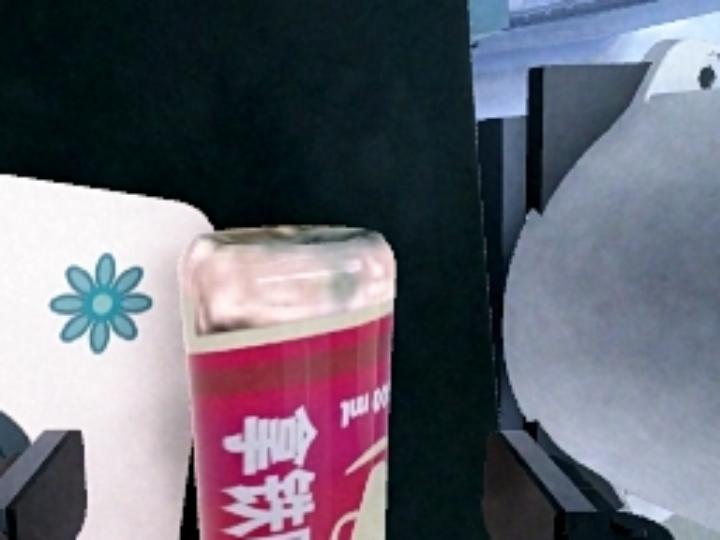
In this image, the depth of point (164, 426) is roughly 20.1 centimetres.
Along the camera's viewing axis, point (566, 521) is 11.2 centimetres out.
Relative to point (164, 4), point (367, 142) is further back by 3.3 centimetres.
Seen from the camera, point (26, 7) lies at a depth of 17.4 centimetres.
